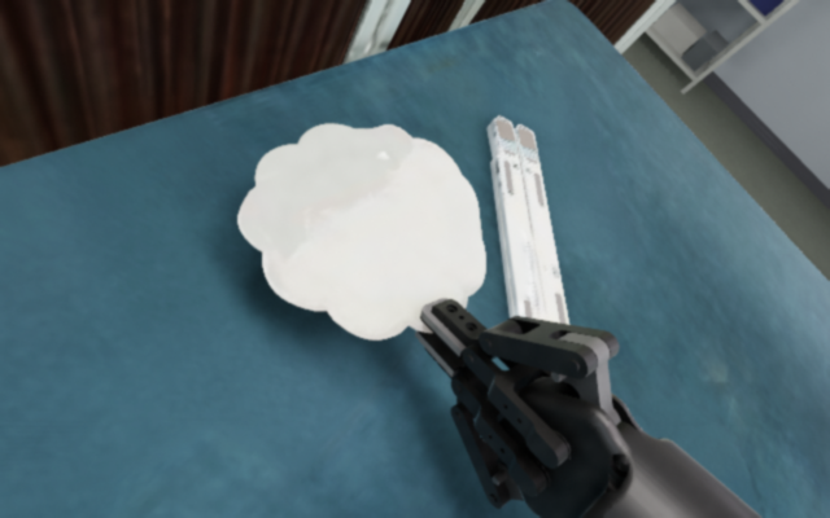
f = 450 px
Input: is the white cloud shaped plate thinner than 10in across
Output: yes
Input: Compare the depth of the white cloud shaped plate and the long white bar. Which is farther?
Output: long white bar
